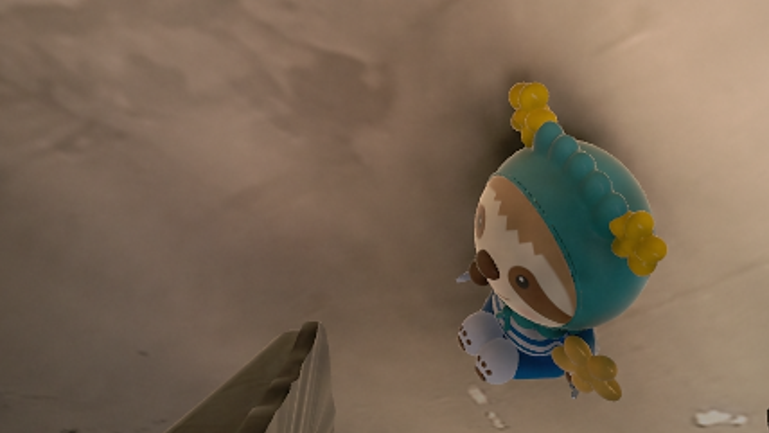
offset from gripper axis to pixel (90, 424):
Left: 4.0 inches, down: 2.6 inches.
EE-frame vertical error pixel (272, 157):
Up: 0.5 inches.
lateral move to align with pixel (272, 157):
Left: 1.8 inches.
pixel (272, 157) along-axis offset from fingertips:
1.6 inches.
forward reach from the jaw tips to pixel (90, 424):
2.1 inches.
